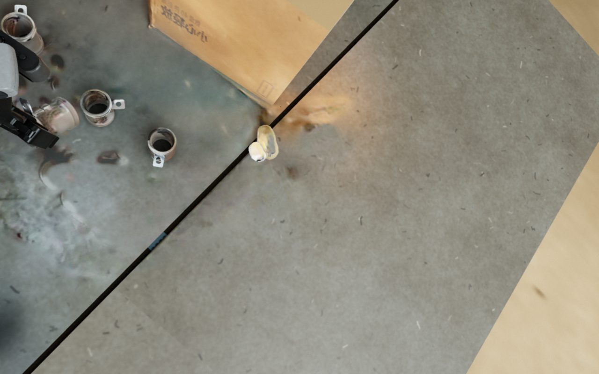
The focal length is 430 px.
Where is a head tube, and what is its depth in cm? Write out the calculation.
Pixel: (160, 158)
Opposite edges: (161, 127), (161, 167)
Size in pixels = 167 - 127 = 40 px
Physical size ≈ 8.2 cm
Depth = focal length * physical size / size in pixels = 430 * 8.2 / 40 = 88.1 cm
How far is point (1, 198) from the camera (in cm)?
84.7
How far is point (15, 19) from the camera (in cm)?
84.8
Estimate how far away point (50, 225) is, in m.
0.866
